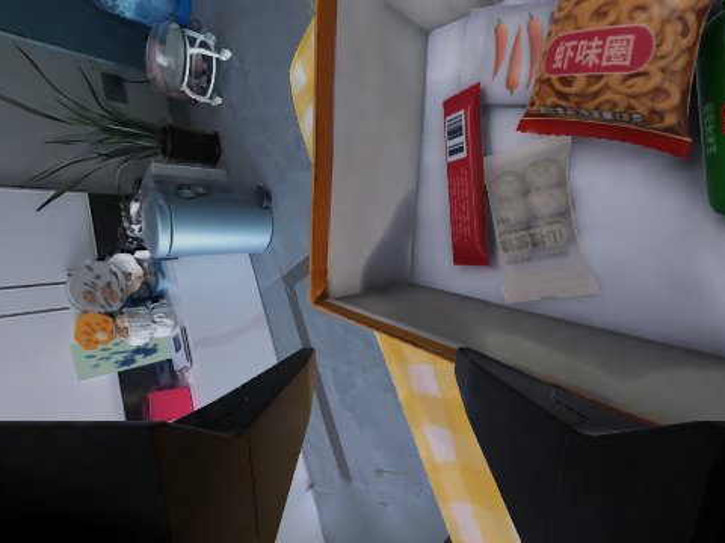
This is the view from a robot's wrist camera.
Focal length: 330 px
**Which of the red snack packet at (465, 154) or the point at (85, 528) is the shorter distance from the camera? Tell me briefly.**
It looks like the point at (85, 528) is nearer.

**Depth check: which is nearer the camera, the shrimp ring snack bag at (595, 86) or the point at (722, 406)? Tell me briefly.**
The point at (722, 406) is closer to the camera.

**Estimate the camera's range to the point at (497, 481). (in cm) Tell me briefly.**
Looks like 8.1 centimeters.

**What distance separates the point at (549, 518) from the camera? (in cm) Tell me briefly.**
I'd say 6.3 centimeters.

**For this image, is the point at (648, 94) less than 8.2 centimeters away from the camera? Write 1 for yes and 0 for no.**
0

